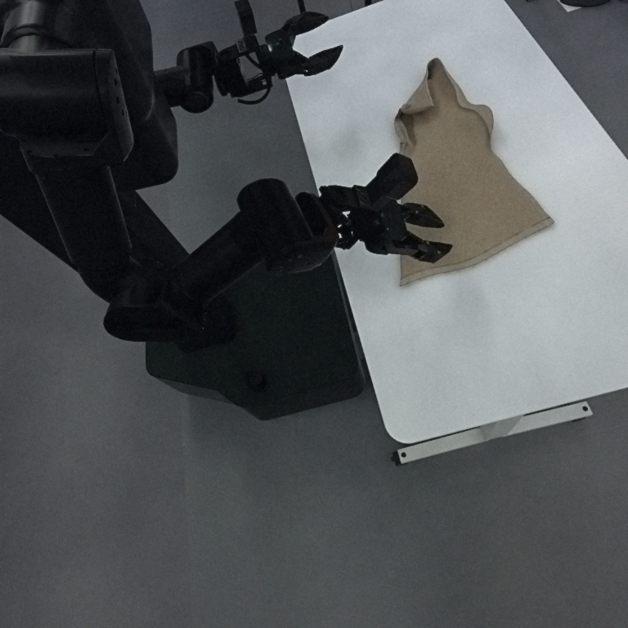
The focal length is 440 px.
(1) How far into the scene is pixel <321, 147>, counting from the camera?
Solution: Approximately 106.6cm
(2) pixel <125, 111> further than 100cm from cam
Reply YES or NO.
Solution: NO
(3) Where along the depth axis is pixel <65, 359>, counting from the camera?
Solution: Approximately 193.2cm
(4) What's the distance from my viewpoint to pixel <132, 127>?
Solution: Approximately 68.1cm
